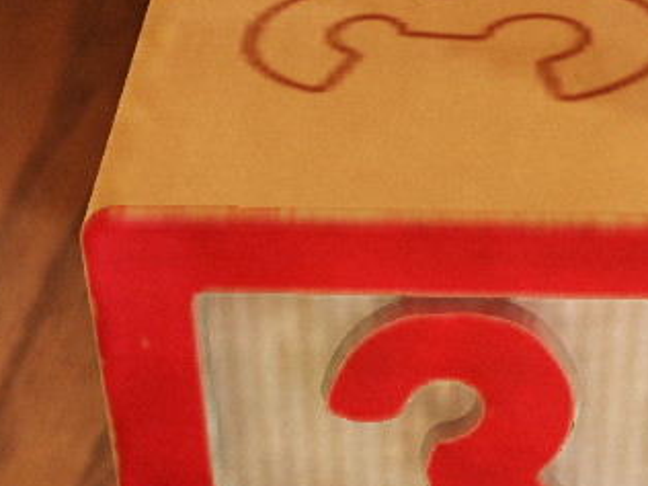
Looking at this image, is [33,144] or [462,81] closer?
[462,81]

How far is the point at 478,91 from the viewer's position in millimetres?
80

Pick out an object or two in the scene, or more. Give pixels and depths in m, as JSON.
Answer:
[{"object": "wooden number block", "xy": [546, 327], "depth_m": 0.076}]

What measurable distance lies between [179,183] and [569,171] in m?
0.02

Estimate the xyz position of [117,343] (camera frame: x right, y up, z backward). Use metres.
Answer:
(-0.009, -0.004, -0.078)

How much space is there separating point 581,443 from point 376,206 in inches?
0.61

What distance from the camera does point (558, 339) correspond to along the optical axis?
0.252 ft

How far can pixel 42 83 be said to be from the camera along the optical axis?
0.11 m

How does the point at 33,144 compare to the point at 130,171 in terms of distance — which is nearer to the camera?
the point at 130,171

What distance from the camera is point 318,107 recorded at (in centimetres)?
7.9

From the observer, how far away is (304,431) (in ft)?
0.27

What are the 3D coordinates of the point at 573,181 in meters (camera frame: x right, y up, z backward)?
(0.010, 0.002, -0.074)

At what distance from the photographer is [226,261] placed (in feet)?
0.24

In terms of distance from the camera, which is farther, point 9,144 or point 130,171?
point 9,144

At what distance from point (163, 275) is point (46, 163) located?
1.45 inches

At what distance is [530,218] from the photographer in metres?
0.07

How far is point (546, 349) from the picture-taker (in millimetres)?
76
